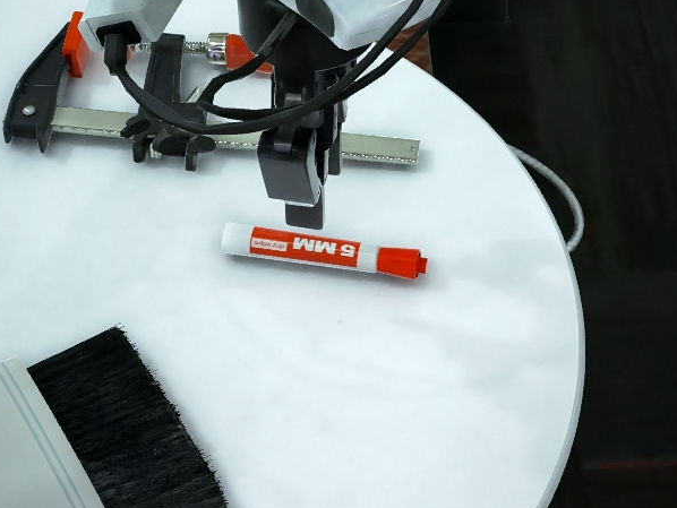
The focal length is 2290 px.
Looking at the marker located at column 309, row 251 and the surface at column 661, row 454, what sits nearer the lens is the marker located at column 309, row 251.
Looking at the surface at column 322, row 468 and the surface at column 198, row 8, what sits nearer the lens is the surface at column 322, row 468.
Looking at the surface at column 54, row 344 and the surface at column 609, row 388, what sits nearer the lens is the surface at column 54, row 344.
